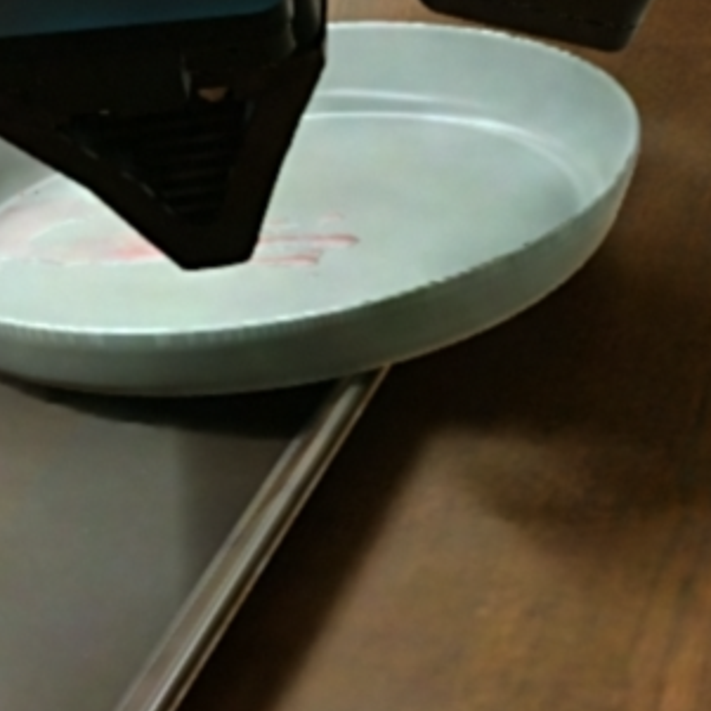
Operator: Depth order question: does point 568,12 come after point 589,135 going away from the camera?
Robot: No.
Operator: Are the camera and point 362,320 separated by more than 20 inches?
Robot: Yes.
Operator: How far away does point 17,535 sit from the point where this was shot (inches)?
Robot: 28.2 inches.
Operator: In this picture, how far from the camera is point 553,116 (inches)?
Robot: 33.5 inches.
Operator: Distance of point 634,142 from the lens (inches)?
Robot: 31.1 inches.
